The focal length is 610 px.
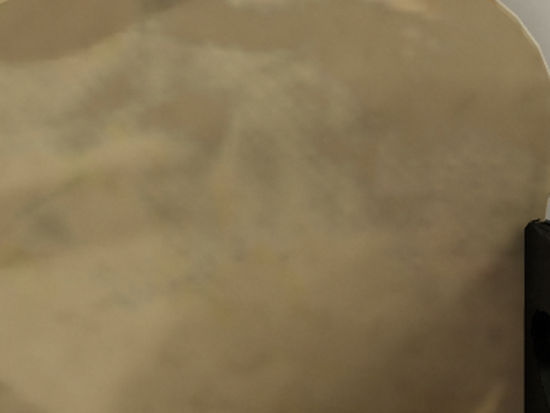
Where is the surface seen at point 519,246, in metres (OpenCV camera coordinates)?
(0.034, 0.006, 0.087)

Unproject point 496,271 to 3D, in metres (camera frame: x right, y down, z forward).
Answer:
(0.031, 0.009, 0.087)

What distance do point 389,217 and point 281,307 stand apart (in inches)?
0.78

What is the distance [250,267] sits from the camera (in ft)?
0.283

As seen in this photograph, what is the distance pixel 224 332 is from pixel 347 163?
0.030 meters

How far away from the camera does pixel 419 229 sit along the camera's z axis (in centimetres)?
8.7

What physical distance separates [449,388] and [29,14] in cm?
8.0

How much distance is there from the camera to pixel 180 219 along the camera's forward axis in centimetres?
8.6

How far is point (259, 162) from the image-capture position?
0.283ft

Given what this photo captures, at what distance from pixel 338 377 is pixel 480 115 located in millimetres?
42

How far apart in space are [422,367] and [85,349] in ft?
0.157

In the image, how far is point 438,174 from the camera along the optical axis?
87 mm

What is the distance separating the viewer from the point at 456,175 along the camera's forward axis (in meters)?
0.087

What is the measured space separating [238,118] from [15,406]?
0.052 m

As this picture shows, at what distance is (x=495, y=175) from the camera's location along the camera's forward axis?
0.286 ft

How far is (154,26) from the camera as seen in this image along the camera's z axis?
8.6 cm

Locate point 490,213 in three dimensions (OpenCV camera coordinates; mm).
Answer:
(30, 1, 87)

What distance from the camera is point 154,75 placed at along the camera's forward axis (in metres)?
0.086
